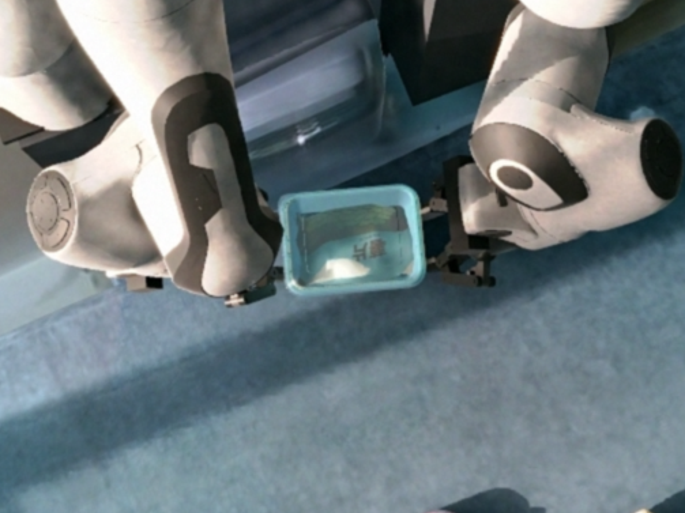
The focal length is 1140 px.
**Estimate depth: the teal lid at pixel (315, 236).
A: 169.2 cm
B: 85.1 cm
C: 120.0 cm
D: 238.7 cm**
C: 120.0 cm

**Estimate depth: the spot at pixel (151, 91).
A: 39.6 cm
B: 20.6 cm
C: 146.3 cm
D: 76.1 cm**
D: 76.1 cm

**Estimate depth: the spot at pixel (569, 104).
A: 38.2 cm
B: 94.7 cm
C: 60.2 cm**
B: 94.7 cm

